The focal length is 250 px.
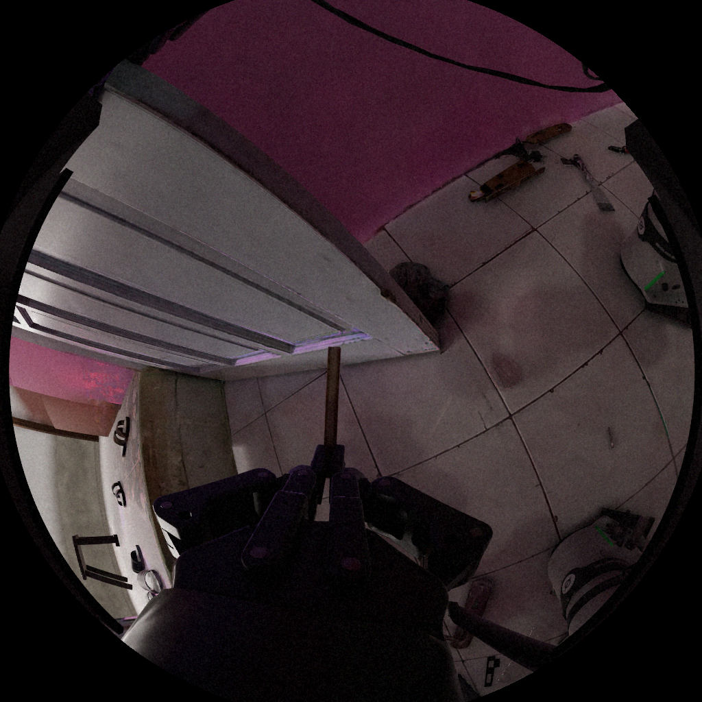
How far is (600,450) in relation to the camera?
0.929 ft

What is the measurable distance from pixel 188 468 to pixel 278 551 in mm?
831

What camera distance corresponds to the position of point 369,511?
0.100 meters

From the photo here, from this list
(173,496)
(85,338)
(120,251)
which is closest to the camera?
(173,496)

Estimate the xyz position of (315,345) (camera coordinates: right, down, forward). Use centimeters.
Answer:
(-6.9, -1.0, 48.3)

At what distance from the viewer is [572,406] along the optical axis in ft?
1.113

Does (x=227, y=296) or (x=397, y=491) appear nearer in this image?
(x=397, y=491)

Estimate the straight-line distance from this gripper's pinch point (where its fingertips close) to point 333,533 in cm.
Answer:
9.0

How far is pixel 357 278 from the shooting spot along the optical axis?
0.248 meters

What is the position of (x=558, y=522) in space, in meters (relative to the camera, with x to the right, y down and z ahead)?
(0.394, 0.325, 0.290)

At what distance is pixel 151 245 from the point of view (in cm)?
17.3

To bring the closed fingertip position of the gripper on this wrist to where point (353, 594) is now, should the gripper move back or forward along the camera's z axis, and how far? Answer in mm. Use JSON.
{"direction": "back", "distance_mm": 108}

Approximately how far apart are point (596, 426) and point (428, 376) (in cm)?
37.5

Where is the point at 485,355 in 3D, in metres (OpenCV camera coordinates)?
(0.267, 0.009, 0.459)

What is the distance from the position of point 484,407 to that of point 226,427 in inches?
33.40

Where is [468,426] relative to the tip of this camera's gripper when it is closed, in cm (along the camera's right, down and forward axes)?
(24.2, 7.6, 29.1)

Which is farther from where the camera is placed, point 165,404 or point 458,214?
point 165,404

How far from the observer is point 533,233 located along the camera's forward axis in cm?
43.8

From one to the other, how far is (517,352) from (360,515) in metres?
0.476

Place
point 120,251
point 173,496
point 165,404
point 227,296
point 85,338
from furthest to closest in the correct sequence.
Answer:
point 165,404
point 85,338
point 227,296
point 120,251
point 173,496

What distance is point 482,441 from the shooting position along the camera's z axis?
422 mm

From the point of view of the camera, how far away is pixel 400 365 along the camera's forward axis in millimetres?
555

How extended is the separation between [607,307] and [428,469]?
0.509 metres

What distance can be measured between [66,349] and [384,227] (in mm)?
1063

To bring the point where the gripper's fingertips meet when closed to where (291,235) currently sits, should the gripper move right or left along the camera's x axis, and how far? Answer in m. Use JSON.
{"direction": "left", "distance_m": 0.033}

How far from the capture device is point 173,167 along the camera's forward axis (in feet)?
0.330

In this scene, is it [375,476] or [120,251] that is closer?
[120,251]
